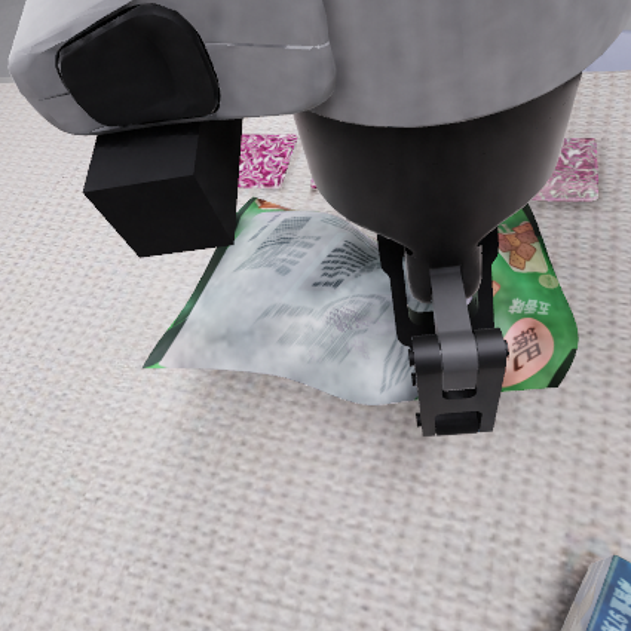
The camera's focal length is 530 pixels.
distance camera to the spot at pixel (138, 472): 32.5 cm
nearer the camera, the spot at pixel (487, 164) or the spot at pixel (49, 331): the spot at pixel (487, 164)
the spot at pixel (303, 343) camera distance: 24.6 cm
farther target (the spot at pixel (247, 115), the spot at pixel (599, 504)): the spot at pixel (599, 504)
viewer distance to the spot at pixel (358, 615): 26.6 cm
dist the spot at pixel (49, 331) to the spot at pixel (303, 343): 23.6 cm
